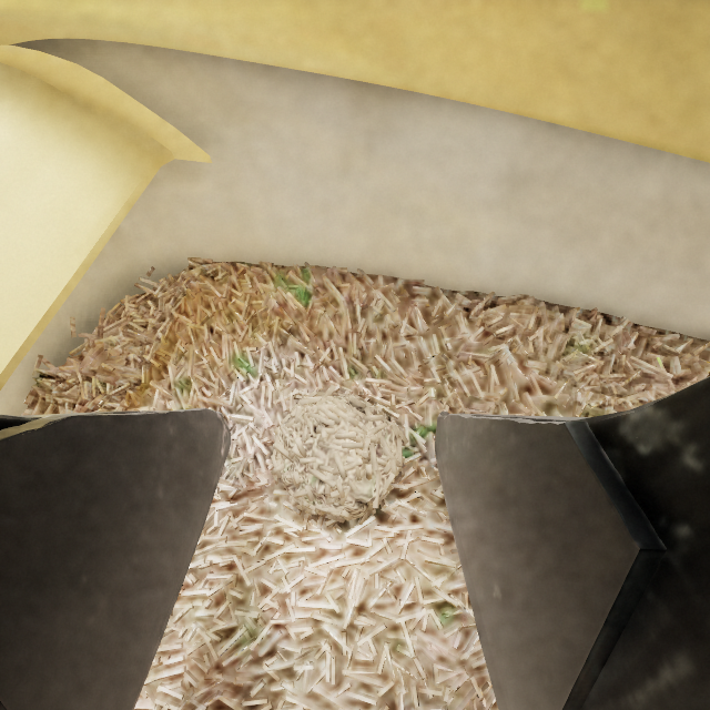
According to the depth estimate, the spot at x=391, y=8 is 6.2 cm from the camera.
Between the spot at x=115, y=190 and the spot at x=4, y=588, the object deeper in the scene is the spot at x=115, y=190.
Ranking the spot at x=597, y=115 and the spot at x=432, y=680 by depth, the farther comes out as the spot at x=432, y=680.
